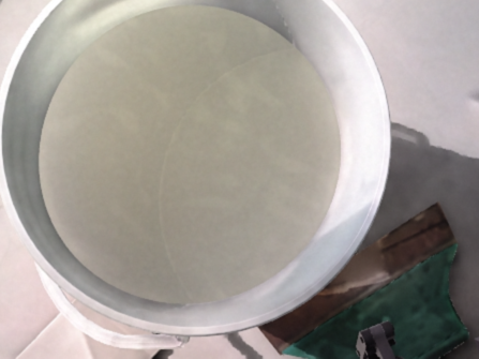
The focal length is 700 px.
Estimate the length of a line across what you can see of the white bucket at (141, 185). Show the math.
True size: about 25.2 cm
Edge pixels: (13, 229), (369, 51)
Apparent size = sqrt((369 - 13)^2 + (229 - 51)^2) = 398 px
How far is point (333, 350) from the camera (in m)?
0.67
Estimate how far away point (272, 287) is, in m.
0.48
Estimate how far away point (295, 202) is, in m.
0.53
